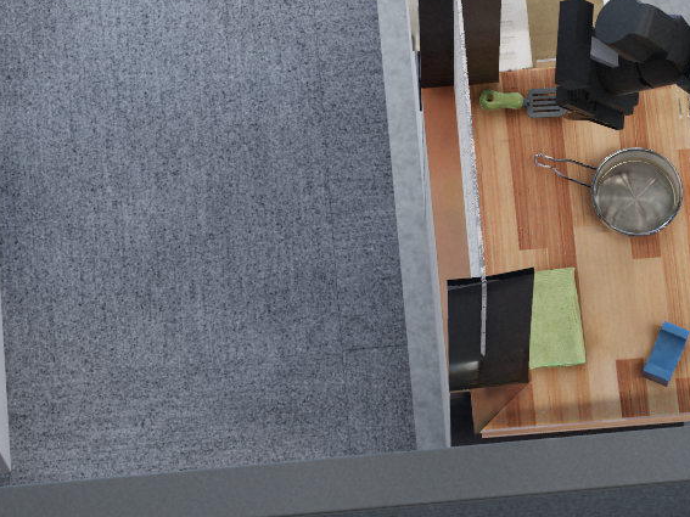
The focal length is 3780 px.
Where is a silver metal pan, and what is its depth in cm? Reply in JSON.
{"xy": [620, 186], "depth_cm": 410.3}
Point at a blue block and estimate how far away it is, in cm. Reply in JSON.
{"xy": [667, 352], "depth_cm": 404.3}
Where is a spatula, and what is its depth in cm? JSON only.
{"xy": [520, 101], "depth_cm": 411.5}
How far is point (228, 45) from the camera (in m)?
4.75
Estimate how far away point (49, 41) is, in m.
4.75
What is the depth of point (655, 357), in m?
4.04
